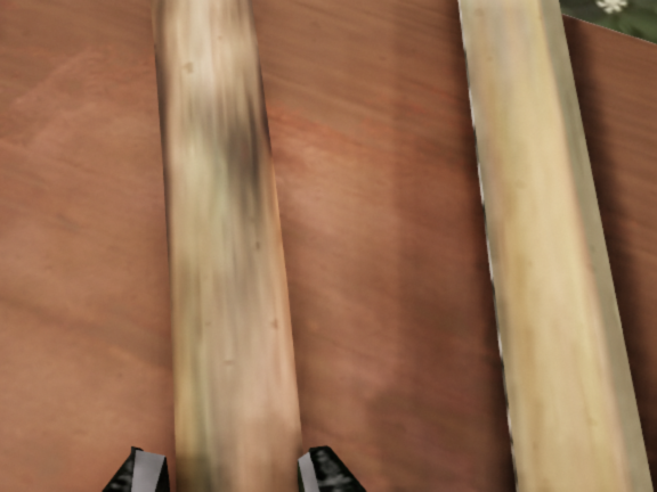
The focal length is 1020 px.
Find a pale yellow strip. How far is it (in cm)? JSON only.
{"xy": [593, 434], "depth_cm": 17.1}
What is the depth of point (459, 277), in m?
0.20
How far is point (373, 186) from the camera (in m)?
0.21
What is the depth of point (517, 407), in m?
0.17
